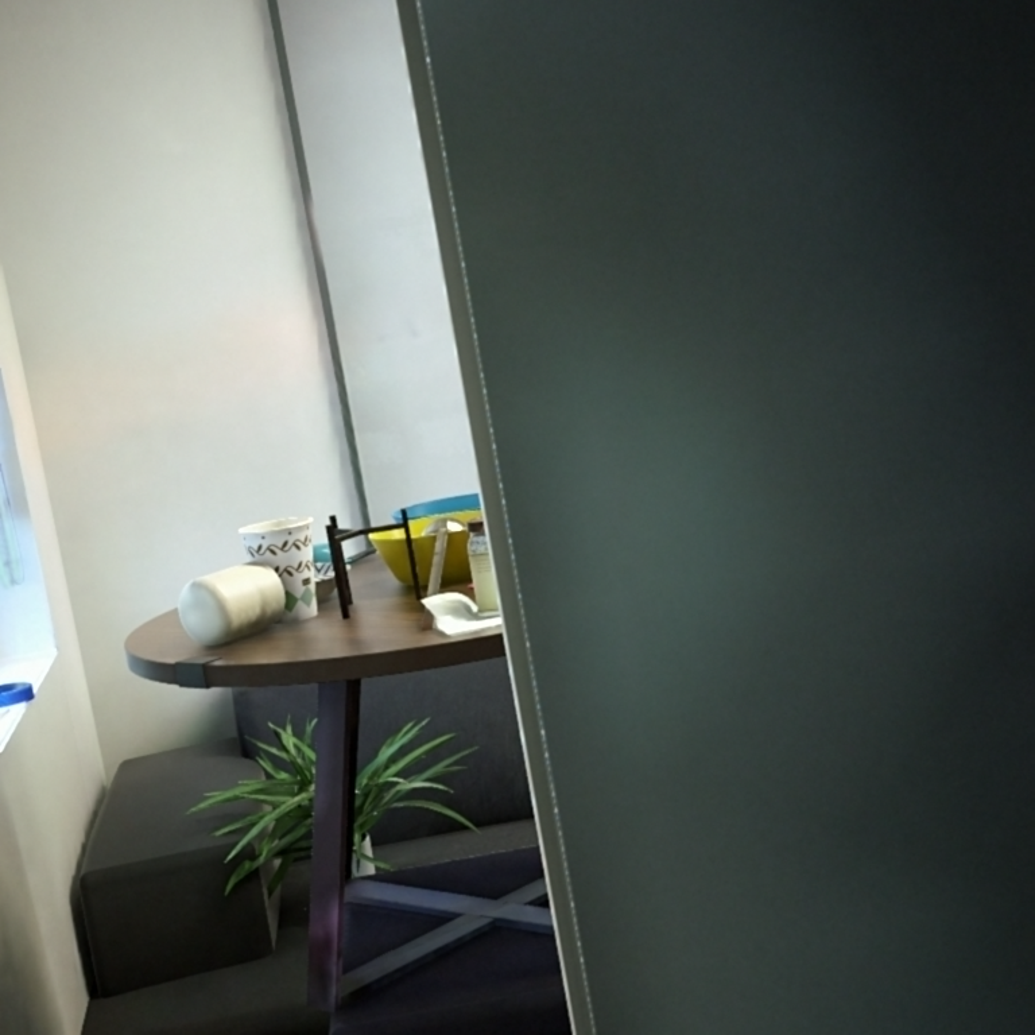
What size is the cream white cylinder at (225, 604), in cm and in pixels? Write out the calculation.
Physical span ≈ 12.3 cm
Endpoints: (180, 620), (282, 586)
Span in the image = √((282 - 180)² + (620 - 586)²) = 108 px
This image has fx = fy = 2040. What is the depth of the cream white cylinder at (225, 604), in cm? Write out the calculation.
Depth = focal length × physical span / span in the image = 2040 × 12.3 / 108 = 232.3 cm
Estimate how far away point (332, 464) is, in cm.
397.0
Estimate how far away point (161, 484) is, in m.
3.936
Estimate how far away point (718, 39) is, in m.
0.875
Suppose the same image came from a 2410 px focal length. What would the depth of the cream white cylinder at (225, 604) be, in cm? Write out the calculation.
Depth = focal length × physical span / span in the image = 2410 × 12.3 / 108 = 274.5 cm
